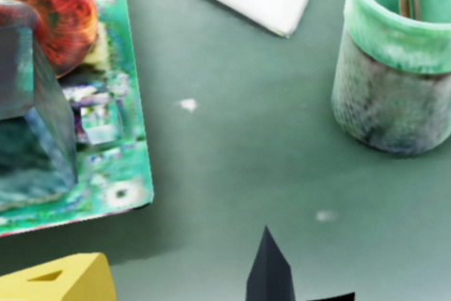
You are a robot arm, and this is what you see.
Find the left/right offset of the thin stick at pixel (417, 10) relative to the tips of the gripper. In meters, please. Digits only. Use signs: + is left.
-0.039
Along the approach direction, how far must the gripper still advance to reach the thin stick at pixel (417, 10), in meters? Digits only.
0.135
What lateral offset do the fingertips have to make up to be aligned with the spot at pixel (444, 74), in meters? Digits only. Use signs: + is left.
-0.046
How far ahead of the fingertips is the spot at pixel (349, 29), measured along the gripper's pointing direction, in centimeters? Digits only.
12.2
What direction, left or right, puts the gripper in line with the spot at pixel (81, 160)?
left
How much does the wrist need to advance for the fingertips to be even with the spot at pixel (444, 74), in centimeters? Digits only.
10.7
